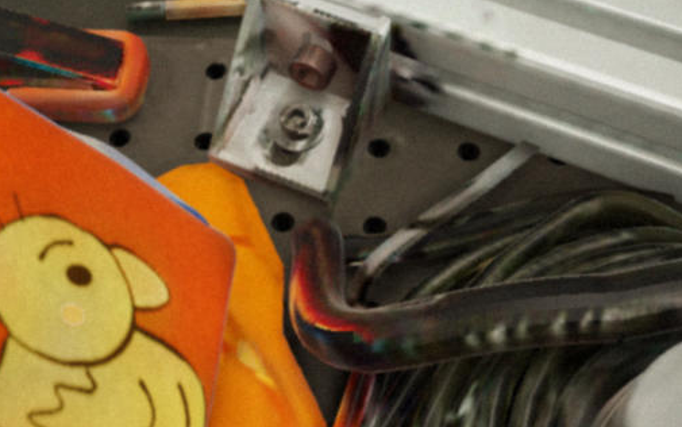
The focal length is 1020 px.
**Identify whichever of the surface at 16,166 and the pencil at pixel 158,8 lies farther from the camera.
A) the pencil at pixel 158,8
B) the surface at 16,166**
A)

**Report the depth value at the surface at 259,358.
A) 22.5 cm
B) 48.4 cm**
A)

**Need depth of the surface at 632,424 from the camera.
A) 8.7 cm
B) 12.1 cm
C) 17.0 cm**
C)

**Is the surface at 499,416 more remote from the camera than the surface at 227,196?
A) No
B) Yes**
A)

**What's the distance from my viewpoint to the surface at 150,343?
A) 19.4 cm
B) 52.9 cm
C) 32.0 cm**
A)

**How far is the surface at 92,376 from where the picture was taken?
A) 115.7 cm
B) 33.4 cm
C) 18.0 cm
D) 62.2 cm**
C)

